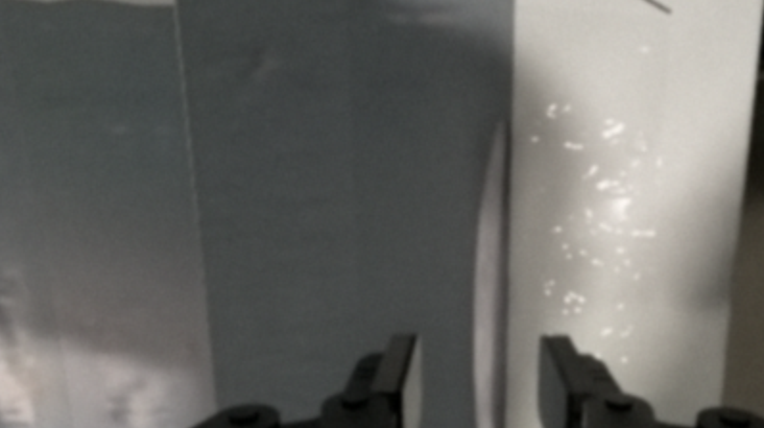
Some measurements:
Is the spot at (221, 129) leftwards compared to the claw? Return a boolean.
True

In the wrist-mounted camera's picture, how far above or below the tool's aim does the light grey strip near (492, 240) appear?
Approximately 25 millimetres up.

What forward distance along the approach axis separates the fingertips from the light grey strip near (492, 240)?
Approximately 50 millimetres.

Along the line the hand is pointing, how far ahead of the fingertips does the spot at (154, 45) lie?
Estimated 50 millimetres.

Is the gripper lined up with the spot at (262, 283) to within 30 millimetres? Return a boolean.
False

Do I correct left or right to get aligned with the spot at (154, 45)?
From what I can see, left.

Determine, in the wrist camera frame, whether the TCP must shift up or down to point straight at the spot at (154, 45).
That's a move up.

What lateral offset separates the light grey strip near (492, 240) from the gripper's fingertips?
Maybe 5 millimetres right.

